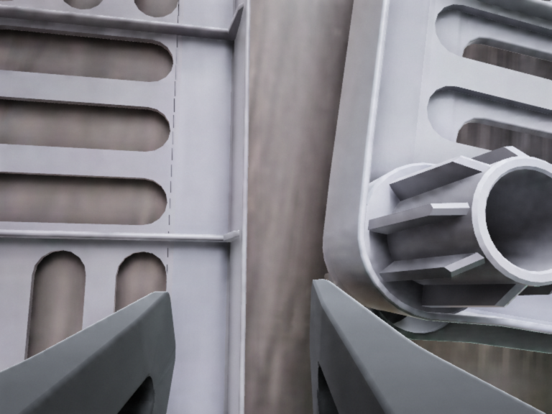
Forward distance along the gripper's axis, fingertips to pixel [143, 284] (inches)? 1.3 in.
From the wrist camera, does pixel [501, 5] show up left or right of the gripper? Right.
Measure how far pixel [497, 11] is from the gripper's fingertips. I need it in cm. 8.6 cm.
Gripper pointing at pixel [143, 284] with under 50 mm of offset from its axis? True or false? True.
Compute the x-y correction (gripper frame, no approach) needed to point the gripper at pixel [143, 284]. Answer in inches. Left: 1.1 in, then down: 0.6 in.
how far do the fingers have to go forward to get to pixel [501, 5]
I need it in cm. 4.3 cm.
